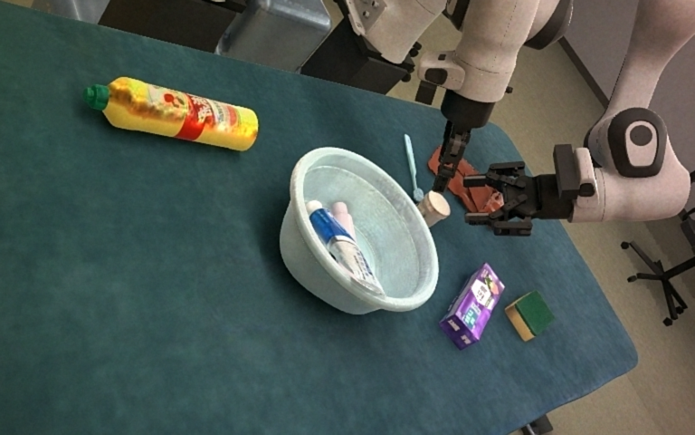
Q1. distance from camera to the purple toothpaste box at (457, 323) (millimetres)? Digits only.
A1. 940

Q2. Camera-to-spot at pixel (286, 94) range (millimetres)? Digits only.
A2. 1043

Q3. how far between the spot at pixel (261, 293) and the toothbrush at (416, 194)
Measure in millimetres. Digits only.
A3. 458

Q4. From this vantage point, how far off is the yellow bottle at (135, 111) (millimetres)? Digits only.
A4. 719

